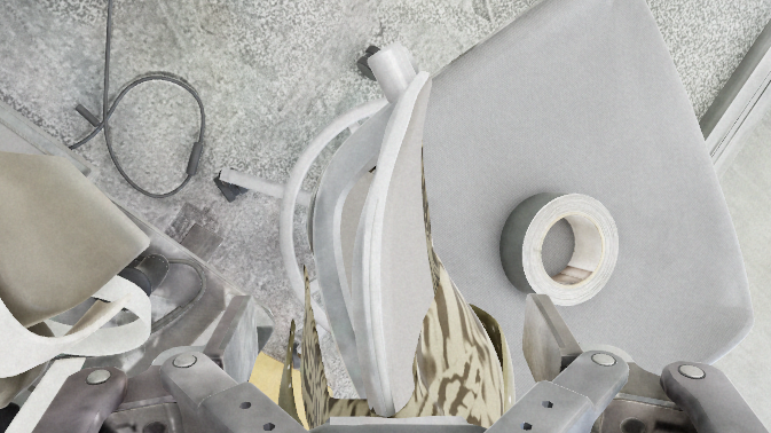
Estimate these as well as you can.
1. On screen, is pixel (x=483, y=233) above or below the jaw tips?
above
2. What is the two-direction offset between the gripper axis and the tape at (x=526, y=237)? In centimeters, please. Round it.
15 centimeters right / 12 centimeters down
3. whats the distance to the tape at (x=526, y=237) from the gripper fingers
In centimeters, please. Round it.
44 centimeters
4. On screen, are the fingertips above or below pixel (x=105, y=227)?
below
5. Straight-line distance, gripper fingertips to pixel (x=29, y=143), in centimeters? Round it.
39 centimeters
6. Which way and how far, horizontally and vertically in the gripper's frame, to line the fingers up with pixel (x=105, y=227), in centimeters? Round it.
19 centimeters left / 4 centimeters down
